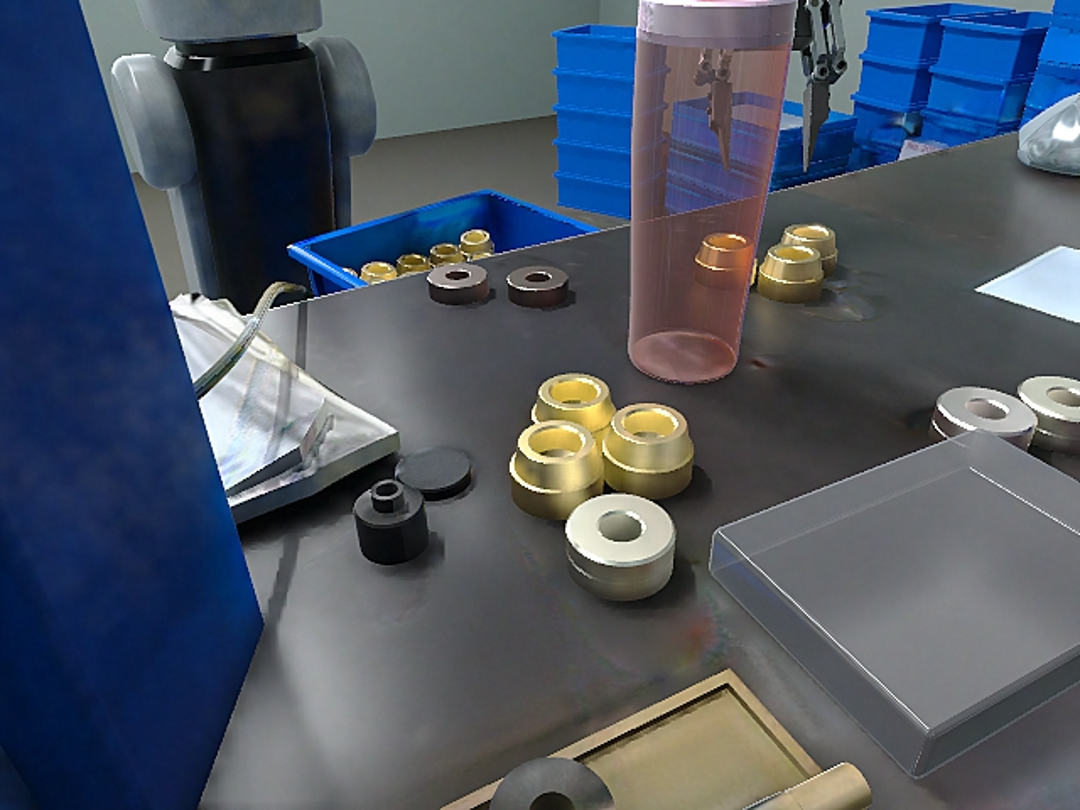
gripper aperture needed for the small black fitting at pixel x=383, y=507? 2.7 cm
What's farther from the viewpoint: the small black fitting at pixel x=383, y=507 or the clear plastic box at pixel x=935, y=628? The small black fitting
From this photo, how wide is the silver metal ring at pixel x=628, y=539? 3.9 cm
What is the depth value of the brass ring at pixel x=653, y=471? 33.7 cm
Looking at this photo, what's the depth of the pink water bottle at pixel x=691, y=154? 35.8 cm
